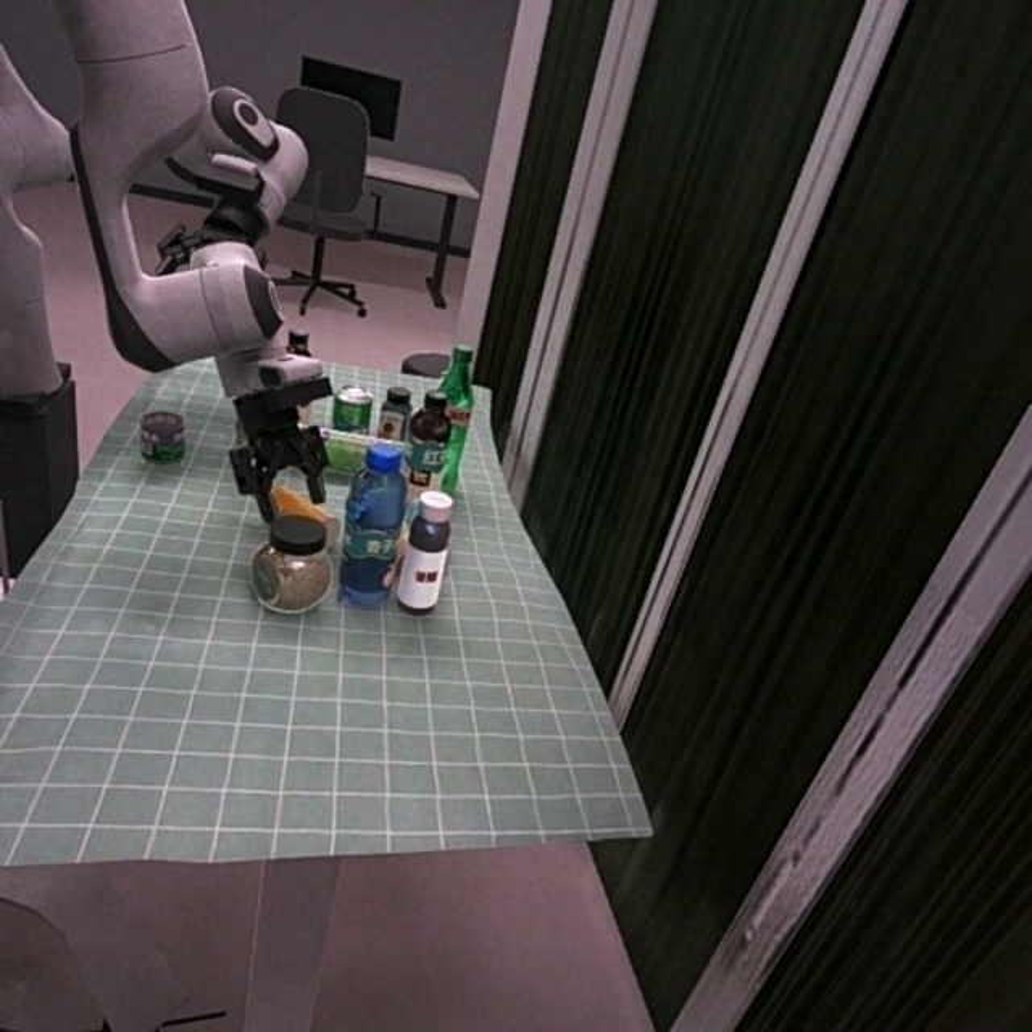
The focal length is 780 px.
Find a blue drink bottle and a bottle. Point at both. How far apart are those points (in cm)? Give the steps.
Blue drink bottle: at (371, 505), depth: about 87.1 cm
Bottle: at (424, 550), depth: about 90.4 cm
Difference across the image: about 7.6 cm
Depth difference = 90.4 - 87.1 = 3.3 cm
Total distance = sqrt(difference across the image^2 + depth difference^2) = sqrt(7.6^2 + 3.3^2) = 8.3 cm
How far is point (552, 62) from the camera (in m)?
1.671
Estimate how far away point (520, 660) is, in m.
0.920
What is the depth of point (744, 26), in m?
1.187
